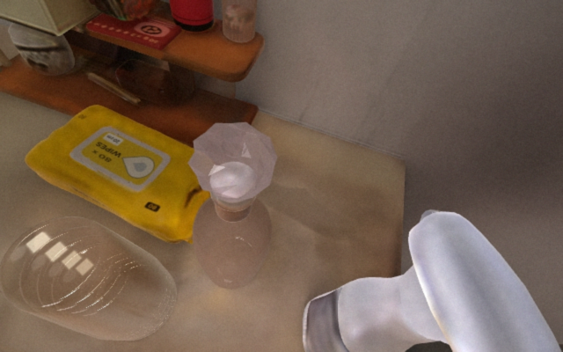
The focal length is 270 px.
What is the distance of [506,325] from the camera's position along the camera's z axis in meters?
0.090

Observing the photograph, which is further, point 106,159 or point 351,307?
point 106,159

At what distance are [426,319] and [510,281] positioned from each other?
4.1 cm

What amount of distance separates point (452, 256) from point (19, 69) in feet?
2.041

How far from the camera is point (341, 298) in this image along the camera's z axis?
0.204 metres

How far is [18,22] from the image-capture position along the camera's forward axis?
294 millimetres

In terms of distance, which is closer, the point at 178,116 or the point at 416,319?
the point at 416,319

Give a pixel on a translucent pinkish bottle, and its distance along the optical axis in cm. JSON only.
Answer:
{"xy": [226, 241], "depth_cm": 20.6}

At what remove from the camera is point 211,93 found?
470 mm

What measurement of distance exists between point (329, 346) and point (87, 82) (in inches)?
20.19

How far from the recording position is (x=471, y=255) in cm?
10.8

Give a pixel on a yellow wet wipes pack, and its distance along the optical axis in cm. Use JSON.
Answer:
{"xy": [147, 185], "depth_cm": 30.9}

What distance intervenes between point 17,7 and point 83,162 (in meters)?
0.169

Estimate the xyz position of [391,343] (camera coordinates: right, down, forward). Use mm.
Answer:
(65, 100, 160)

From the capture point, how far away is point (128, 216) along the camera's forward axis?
0.964 feet

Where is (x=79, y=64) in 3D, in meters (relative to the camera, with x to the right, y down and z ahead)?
(-0.346, -0.191, 0.457)

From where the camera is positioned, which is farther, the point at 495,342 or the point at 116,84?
the point at 116,84

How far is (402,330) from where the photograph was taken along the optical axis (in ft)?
0.469

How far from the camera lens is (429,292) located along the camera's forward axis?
0.115 m
